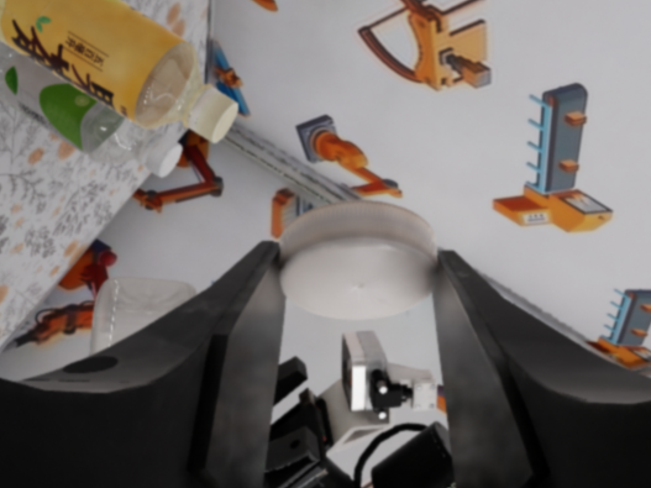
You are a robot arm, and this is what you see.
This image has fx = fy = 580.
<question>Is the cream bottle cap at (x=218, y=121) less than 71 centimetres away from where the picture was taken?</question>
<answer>yes</answer>
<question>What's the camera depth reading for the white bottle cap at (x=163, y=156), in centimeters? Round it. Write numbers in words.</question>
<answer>forty-seven centimetres</answer>
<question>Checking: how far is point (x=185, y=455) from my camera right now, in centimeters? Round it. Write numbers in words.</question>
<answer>eight centimetres</answer>
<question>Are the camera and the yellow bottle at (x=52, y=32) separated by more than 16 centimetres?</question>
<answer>yes</answer>
